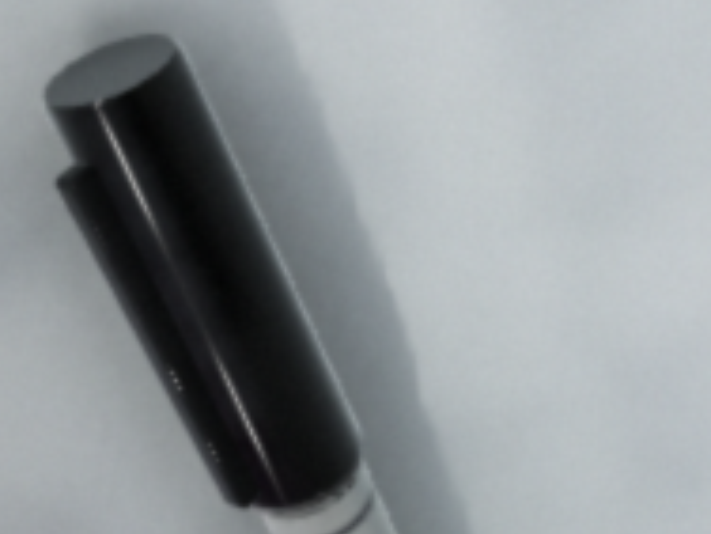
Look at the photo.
Input: distance camera the surface at (x=145, y=176)
Options: 0.108 m | 0.227 m
Output: 0.108 m
Input: What's the distance from my viewpoint to the surface at (x=179, y=187)?
Options: 0.109 m | 0.060 m | 0.018 m | 0.033 m
Output: 0.109 m
Input: Roughly how far is the surface at (x=198, y=376) from the surface at (x=187, y=73) in the actual scene?
Options: 0.057 m | 0.027 m
Output: 0.027 m
Input: how far the surface at (x=274, y=350) from the surface at (x=160, y=229)
Report lengths in metres.
Output: 0.016 m
Input: quick q: the surface at (x=198, y=376) under 0.05 m from the cam?
Options: No | Yes
Output: No
